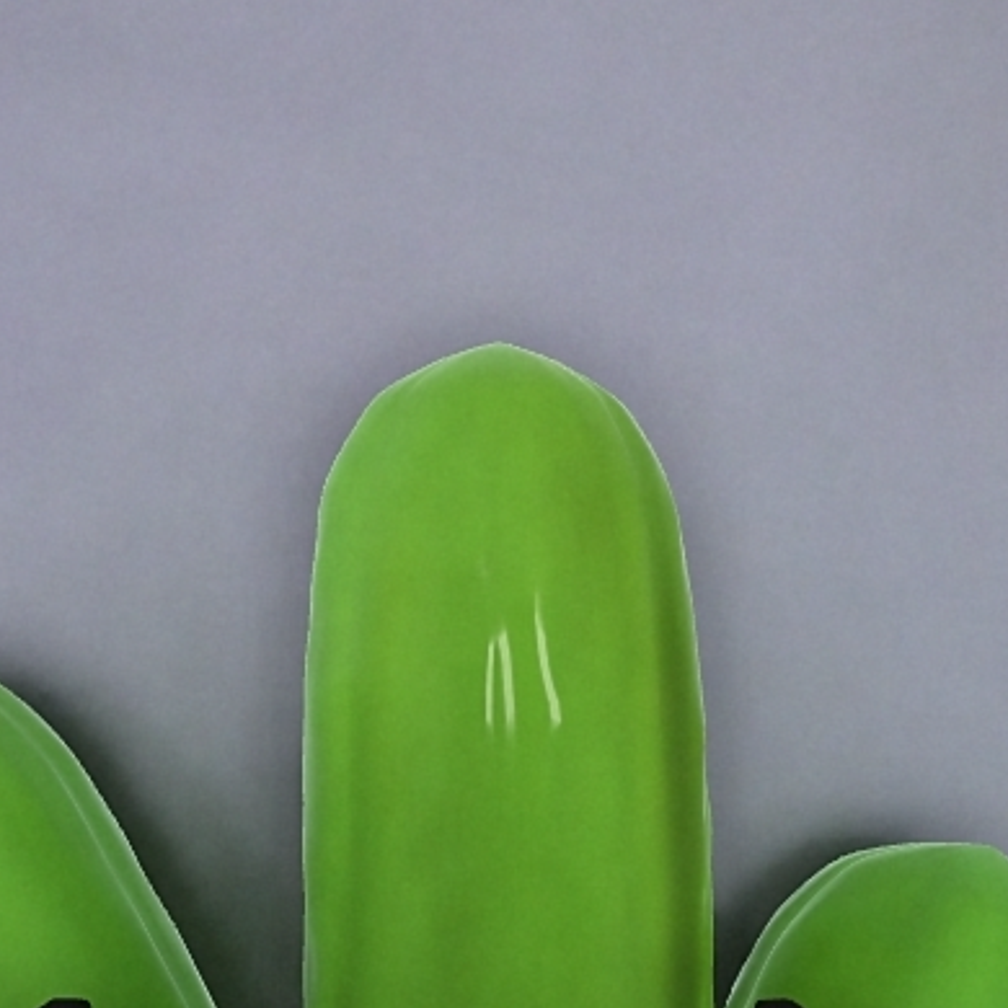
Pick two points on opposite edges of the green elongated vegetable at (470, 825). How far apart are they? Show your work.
Physical span ≈ 4.5 cm
Edge pixels: (302, 825), (710, 825)
Span in the image = 710 - 302 = 408 px
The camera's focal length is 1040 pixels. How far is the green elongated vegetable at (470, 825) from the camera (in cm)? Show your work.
Distance from the camera = focal length * physical span / span in the image = 1040 * 4.5 / 408 = 11.5 cm
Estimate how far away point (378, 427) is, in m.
0.122
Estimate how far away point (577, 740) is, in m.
0.104
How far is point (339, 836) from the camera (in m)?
0.112
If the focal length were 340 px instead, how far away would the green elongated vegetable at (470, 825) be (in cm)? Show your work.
Distance from the camera = focal length * physical span / span in the image = 340 * 4.5 / 408 = 3.8 cm
